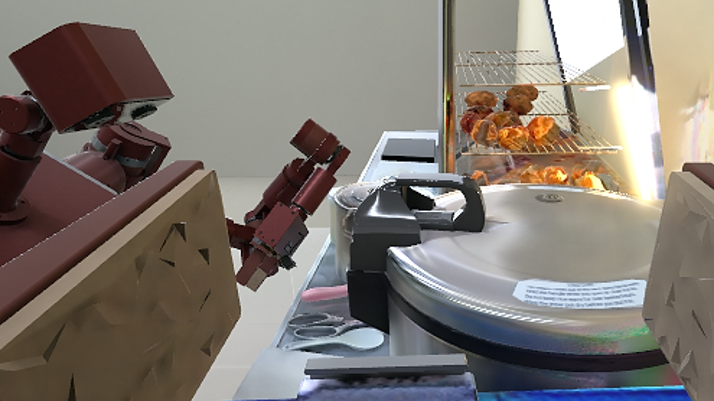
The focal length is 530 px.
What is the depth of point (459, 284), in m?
0.484
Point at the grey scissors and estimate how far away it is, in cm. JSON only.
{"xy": [320, 326], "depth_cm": 98.6}
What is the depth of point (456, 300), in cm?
46.2
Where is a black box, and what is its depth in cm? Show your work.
Location: (420, 156)
Opposite edges: (384, 150), (435, 150)
Apparent size = 435 - 384 = 51 px
Actual size ≈ 20.8 cm
Distance from the camera = focal length * actual size / apparent size = 530 * 20.8 / 51 = 216.2 cm
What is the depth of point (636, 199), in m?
0.696
